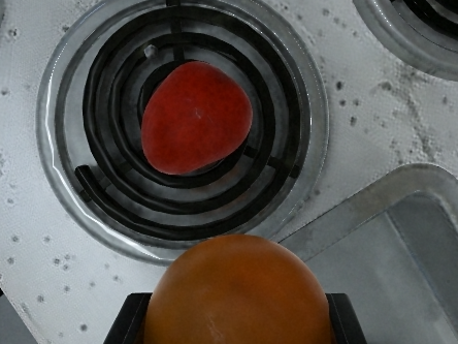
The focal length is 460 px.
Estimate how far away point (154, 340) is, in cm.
9.2
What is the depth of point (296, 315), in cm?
9.0
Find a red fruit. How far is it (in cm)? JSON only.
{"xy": [194, 97], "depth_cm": 16.6}
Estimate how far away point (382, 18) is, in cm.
21.8
